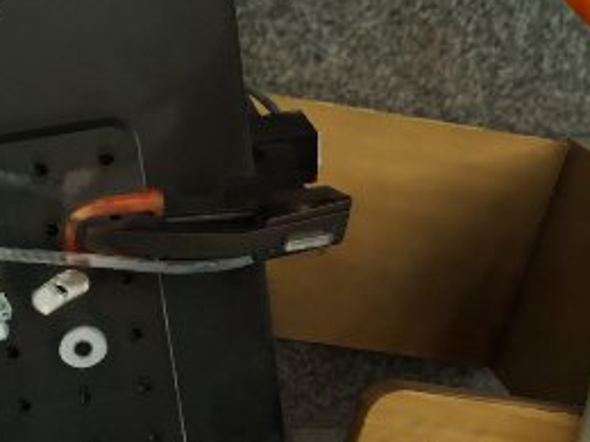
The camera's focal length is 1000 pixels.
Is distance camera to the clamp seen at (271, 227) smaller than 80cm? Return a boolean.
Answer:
true
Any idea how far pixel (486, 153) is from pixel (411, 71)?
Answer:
around 13.1cm
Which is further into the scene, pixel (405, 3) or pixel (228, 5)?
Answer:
pixel (405, 3)
